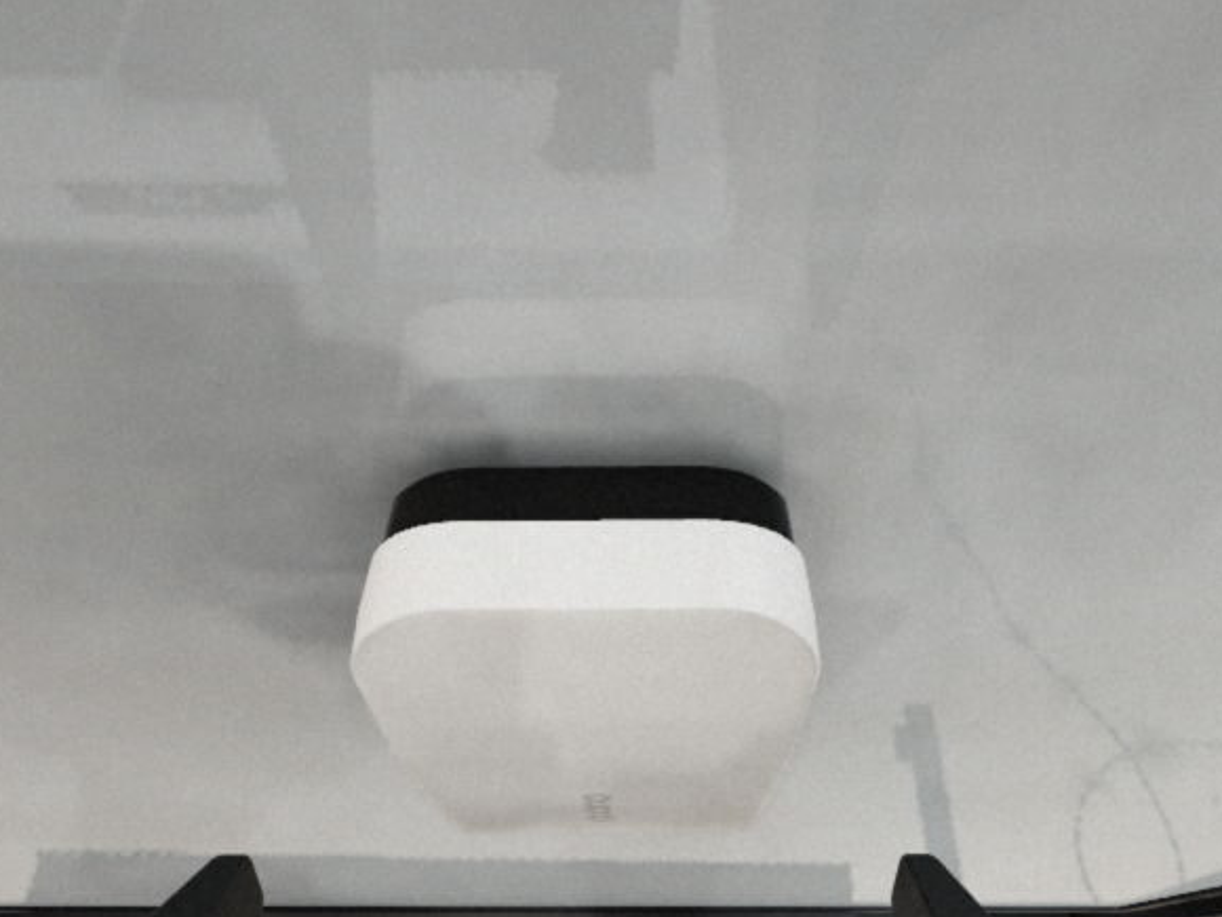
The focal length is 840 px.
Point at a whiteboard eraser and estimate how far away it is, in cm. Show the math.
Location: (687, 610)
Endpoints: (351, 649), (817, 649)
Apparent span = 817 - 351 = 466 px
Actual span: about 5.7 cm
Distance from the camera = focal length * actual span / apparent span = 840 * 5.7 / 466 = 10.3 cm
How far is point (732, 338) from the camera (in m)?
0.094
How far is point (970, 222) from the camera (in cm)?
8.0
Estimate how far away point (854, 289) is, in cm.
8.7
